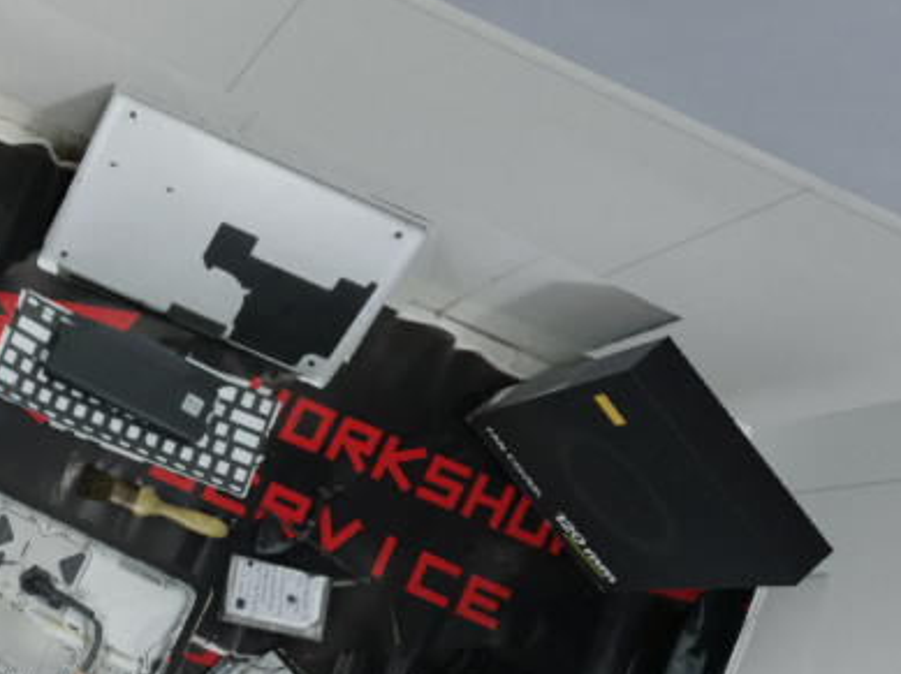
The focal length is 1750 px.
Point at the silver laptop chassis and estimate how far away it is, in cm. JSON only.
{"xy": [3, 668], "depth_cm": 171.1}
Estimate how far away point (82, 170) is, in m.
1.703
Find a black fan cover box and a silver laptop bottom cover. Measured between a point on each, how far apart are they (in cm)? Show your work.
Black fan cover box: at (665, 494), depth: about 158.4 cm
Silver laptop bottom cover: at (207, 204), depth: about 171.4 cm
Offset in the image plane: about 50.0 cm
Depth offset = 171.4 - 158.4 = 13.0 cm
Distance = sqrt(offset in the image plane^2 + depth offset^2) = sqrt(50.0^2 + 13.0^2) = 51.7 cm
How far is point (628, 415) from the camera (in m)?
1.542
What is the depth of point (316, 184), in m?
1.685
